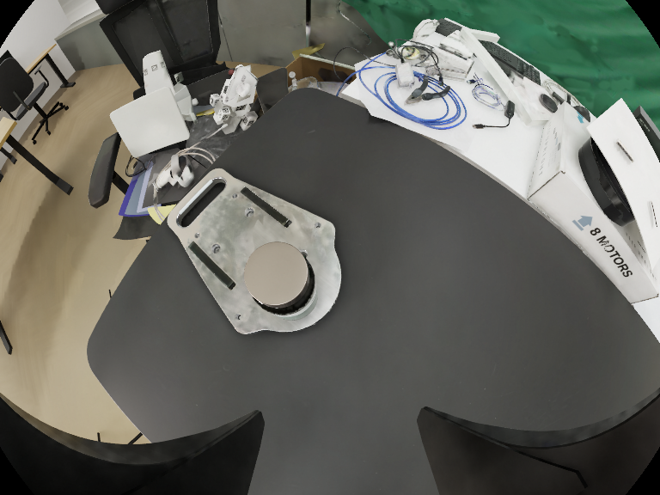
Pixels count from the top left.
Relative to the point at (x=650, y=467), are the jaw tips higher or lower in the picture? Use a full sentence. In the picture, the jaw tips appear higher than the point at (x=650, y=467).
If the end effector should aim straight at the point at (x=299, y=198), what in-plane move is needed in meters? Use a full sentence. In its own frame, the gripper should go toward the point at (x=299, y=198) by 0.051 m left and 0.039 m up.
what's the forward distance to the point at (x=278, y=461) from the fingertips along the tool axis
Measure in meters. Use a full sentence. Measured along the approach axis, the fingertips are short of the point at (x=278, y=461) by 0.081 m.
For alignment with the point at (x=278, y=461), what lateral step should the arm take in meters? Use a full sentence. Taken left-right from the claw, the point at (x=278, y=461) is located 0.073 m left.
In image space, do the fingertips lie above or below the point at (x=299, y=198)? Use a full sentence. In the photo, the fingertips are below the point at (x=299, y=198).
